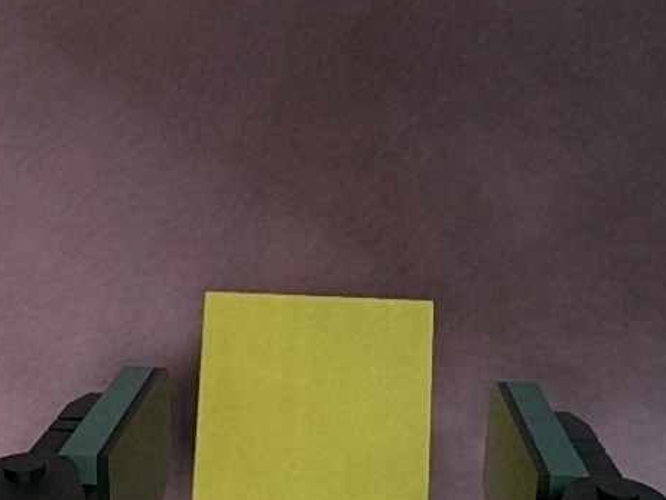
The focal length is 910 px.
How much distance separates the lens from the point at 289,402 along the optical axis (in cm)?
13.7

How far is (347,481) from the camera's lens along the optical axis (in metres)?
0.135

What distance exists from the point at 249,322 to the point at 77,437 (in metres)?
0.032

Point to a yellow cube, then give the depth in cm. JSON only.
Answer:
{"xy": [359, 444], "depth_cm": 13.6}

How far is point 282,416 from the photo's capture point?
0.137 metres

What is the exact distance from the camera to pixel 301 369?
138 millimetres

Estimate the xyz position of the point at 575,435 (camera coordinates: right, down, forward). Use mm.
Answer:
(36, 28, 136)

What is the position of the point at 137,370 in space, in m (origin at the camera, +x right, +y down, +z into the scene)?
(-0.031, 0.020, 0.146)

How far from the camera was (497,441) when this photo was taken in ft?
0.467

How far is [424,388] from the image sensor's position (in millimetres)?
137

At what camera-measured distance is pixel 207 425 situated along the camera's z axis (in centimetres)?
13.6

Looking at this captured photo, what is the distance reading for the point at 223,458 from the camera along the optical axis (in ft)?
0.444
